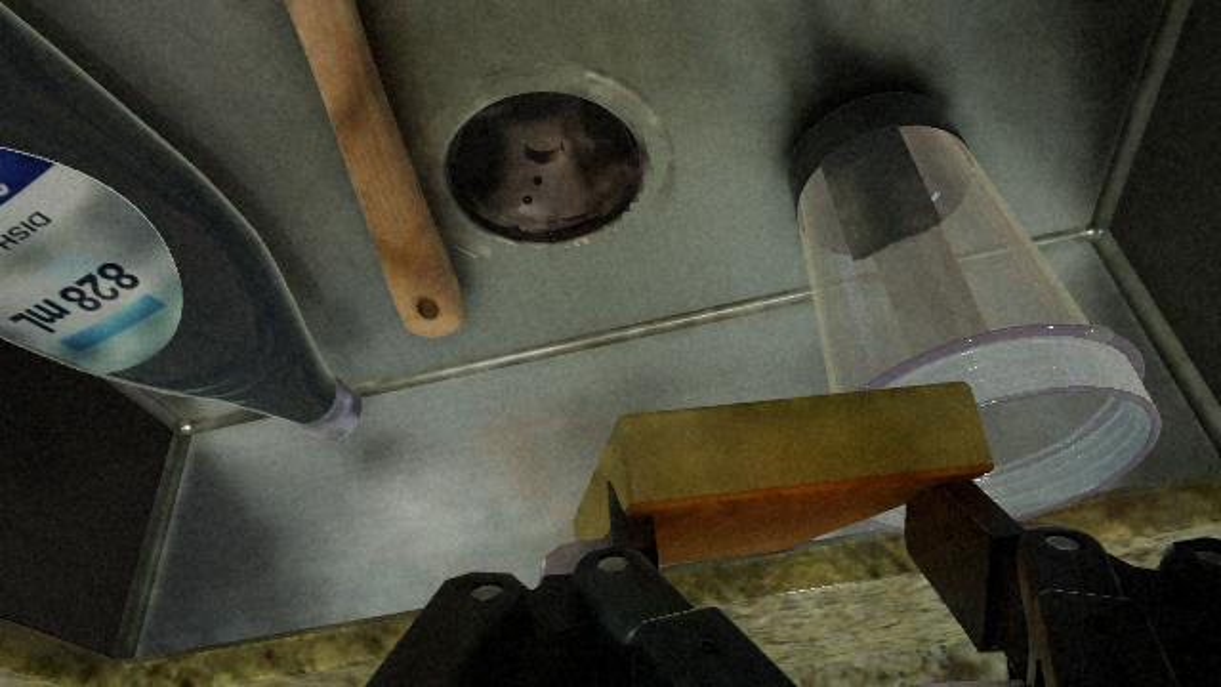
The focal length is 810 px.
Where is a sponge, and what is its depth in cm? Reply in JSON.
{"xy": [828, 474], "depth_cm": 14.2}
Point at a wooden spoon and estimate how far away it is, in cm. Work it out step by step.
Position in the image: (365, 113)
Edge pixels: (349, 173), (407, 152)
Apparent size = sqrt((407 - 349)^2 + (173 - 152)^2) = 62 px
True size ≈ 2.4 cm
Depth = focal length * true size / apparent size = 810 * 2.4 / 62 = 31.4 cm
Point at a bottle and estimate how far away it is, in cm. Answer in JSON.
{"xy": [111, 287], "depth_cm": 30.8}
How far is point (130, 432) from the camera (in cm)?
44.0
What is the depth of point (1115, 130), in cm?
35.7
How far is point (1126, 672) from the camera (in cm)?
8.6
